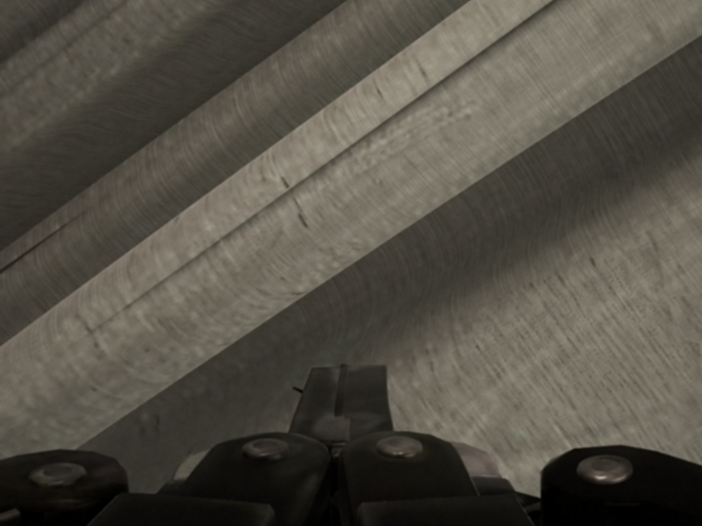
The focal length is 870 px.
Robot, how far up or down in your own frame do you need to shift to line up with point (441, 163)?
a) down 3.5 cm b) up 3.5 cm
Answer: b
Across and up/down, how far is point (215, 98) from where the TCP is pointing?
a) left 9.5 cm, down 7.1 cm b) right 9.5 cm, up 7.1 cm c) right 9.5 cm, down 7.1 cm d) left 9.5 cm, up 7.1 cm
Answer: d
In the direction the gripper is pointing, how far off is point (441, 163)?
a) 24.6 cm b) 40.5 cm c) 66.8 cm d) 110.0 cm
Answer: a
So is point (441, 163) left of the fingers, or right of them?
a) right b) left
Answer: a
